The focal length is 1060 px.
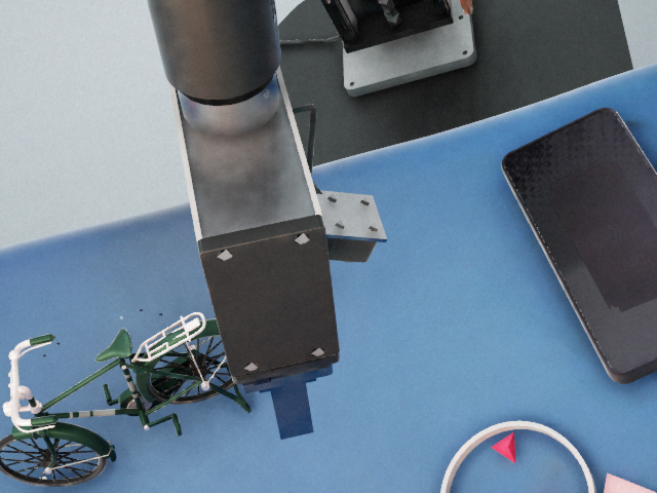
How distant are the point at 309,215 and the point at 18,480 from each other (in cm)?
38.4

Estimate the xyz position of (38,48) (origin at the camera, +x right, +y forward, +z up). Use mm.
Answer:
(-607, 2216, 413)

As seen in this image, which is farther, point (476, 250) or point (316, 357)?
point (476, 250)

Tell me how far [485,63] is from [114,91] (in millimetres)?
971

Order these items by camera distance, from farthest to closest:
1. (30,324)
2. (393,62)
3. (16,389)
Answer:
(393,62), (30,324), (16,389)

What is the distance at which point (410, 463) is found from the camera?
590 millimetres

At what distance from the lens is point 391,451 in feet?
1.96

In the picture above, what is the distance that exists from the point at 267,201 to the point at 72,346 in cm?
40.3

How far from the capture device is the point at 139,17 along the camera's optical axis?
7.027ft

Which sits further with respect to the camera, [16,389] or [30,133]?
[30,133]

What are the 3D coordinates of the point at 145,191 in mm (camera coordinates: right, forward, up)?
(-325, 1881, 98)

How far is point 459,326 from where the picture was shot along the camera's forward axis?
0.62 m

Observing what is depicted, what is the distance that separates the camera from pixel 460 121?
1.27m

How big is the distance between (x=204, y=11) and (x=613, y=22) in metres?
1.01

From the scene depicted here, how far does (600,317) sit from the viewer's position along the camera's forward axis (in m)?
0.57

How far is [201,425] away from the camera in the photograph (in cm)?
65.8

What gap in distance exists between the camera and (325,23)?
144.1 centimetres

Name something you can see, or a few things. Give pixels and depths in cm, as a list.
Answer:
- beige-white ring (540, 428): 56.5 cm
- small green model bicycle (145, 394): 62.1 cm
